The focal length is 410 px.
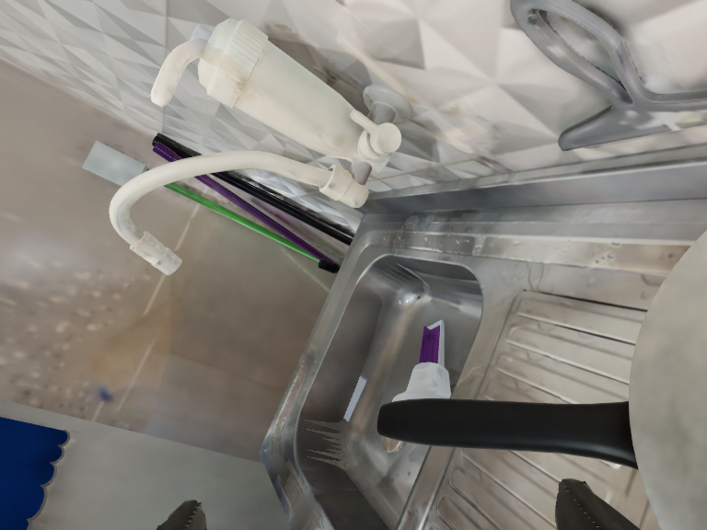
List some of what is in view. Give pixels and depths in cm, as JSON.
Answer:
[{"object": "grey squeegee", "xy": [646, 115], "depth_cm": 27.0}, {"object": "purple broom handle", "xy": [309, 249], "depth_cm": 111.1}, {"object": "green broom handle", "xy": [205, 202], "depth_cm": 106.9}, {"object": "cream tap lever", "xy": [383, 144], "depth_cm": 35.8}, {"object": "steel sink bowl", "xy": [334, 374], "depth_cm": 78.2}]

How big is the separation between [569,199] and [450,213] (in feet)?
0.66

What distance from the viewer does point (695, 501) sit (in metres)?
0.12

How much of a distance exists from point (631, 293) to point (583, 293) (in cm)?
4.3

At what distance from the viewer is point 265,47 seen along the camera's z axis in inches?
13.09

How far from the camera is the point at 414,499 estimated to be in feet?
1.48

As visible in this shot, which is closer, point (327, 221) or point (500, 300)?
point (500, 300)

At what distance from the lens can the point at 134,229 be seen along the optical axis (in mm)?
408

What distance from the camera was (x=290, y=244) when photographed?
116.5cm

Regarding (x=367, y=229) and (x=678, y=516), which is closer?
(x=678, y=516)

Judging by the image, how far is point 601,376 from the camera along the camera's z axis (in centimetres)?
34.2

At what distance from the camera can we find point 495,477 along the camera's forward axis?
15.03 inches

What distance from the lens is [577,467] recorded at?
327 mm

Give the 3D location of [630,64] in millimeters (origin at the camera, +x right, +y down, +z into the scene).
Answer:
(165, -119, 243)

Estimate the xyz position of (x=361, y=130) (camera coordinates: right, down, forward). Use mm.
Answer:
(7, -126, 382)

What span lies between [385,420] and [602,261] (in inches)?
10.09

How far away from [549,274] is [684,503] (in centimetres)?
32.0
